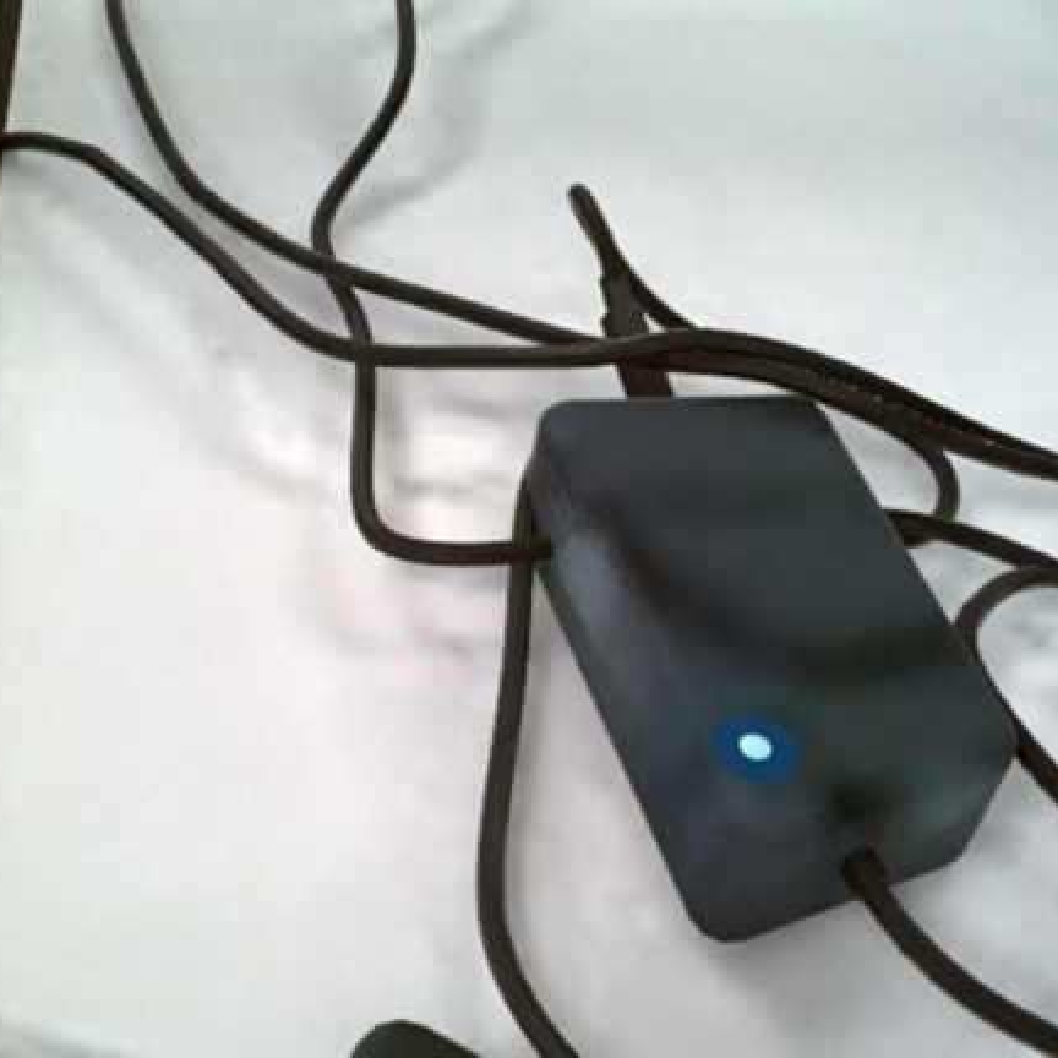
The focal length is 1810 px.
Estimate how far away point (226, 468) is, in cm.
32.8
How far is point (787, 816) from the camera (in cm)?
24.4
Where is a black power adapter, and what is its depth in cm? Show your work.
Location: (699, 557)
Opposite edges: (595, 703), (915, 562)
Size in pixels = √((915 − 595)² + (703 − 562)²) = 350 px
Physical size ≈ 5.5 cm
Distance from the camera = focal length × physical size ÷ size in pixels = 1810 × 5.5 ÷ 350 = 28.4 cm
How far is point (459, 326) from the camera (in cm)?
36.8
